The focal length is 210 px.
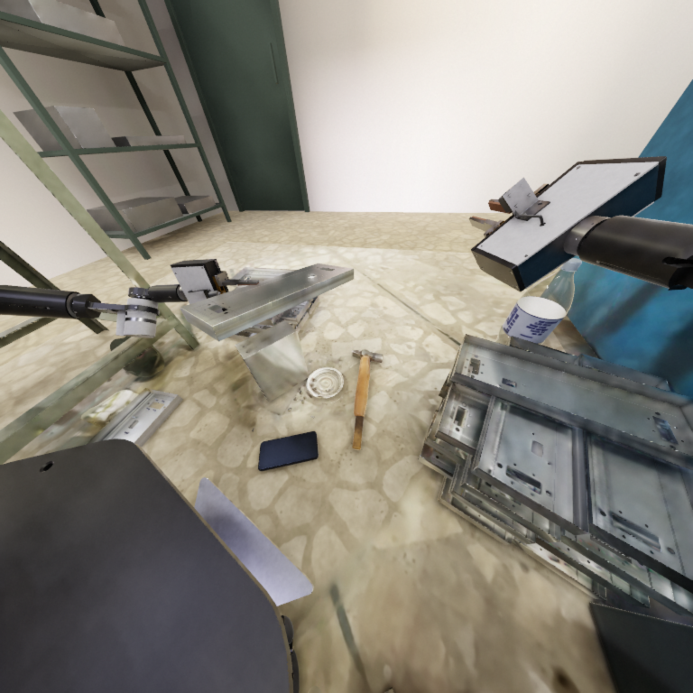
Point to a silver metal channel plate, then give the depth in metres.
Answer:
[289,290], 0.442 metres

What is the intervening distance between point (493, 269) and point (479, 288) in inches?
37.78

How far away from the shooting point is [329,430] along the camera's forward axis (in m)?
0.595

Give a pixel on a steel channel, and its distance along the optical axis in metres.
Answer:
[610, 395], 0.409 metres

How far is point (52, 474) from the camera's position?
0.251 metres

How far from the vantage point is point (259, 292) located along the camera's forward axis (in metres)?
0.440

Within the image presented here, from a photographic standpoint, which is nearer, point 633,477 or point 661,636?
point 661,636

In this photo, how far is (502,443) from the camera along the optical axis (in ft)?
1.260

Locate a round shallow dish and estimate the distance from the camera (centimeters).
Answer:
(325, 381), 71.5 centimeters

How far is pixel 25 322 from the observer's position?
77.3 cm

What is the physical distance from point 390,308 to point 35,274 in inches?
55.38

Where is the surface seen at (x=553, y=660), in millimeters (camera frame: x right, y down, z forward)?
(322, 488, 323)

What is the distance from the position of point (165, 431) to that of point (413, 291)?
1.154 metres

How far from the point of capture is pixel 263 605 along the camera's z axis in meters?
0.172

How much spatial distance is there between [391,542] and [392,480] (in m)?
0.111

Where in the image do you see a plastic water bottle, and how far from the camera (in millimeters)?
[559, 288], 486 millimeters

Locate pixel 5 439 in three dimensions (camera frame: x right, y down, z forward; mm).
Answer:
(-742, 204, 453)

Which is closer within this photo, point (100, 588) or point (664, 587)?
point (100, 588)

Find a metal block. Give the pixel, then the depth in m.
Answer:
[280,364], 0.613 m

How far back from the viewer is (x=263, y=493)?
49.7 centimetres

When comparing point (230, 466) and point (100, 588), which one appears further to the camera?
point (230, 466)

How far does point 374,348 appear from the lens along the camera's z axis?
32.12 inches
